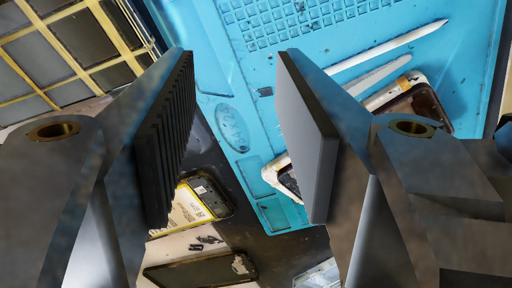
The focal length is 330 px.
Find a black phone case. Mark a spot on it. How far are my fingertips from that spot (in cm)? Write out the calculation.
Where the fingertips would meet: at (235, 80), depth ≈ 11.2 cm
Black phone case: at (239, 266), depth ≈ 43.7 cm
Ahead = object depth − fingertip depth = 43.7 − 11.2 = 32.5 cm
Right of the fingertips ≈ -1.6 cm
Down from the fingertips ≈ 18.5 cm
Distance = √(ahead² + right² + down²) = √(32.5² + (-1.6)² + 18.5²) = 37.4 cm
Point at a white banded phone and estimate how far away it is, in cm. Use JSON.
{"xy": [413, 79], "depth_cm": 25.4}
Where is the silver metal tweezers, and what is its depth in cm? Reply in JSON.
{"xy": [370, 79], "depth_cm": 25.5}
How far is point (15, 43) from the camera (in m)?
0.211
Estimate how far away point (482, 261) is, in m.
0.024
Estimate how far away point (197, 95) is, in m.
0.261
